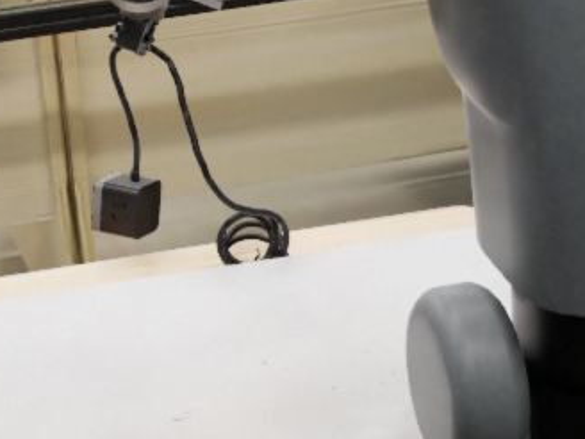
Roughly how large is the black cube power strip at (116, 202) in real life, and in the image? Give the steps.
Real size ≈ 7.8 cm
Edge pixels: (93, 201), (160, 206)
Size in pixels = √((160 − 93)² + (206 − 201)²) = 67 px
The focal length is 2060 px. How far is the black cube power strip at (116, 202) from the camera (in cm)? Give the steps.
Distance = focal length × real size / size in pixels = 2060 × 7.8 / 67 = 239.8 cm
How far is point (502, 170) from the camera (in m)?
1.38
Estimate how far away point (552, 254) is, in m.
1.36
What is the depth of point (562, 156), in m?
1.32
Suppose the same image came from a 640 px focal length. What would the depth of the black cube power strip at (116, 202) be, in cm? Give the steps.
Distance = focal length × real size / size in pixels = 640 × 7.8 / 67 = 74.5 cm
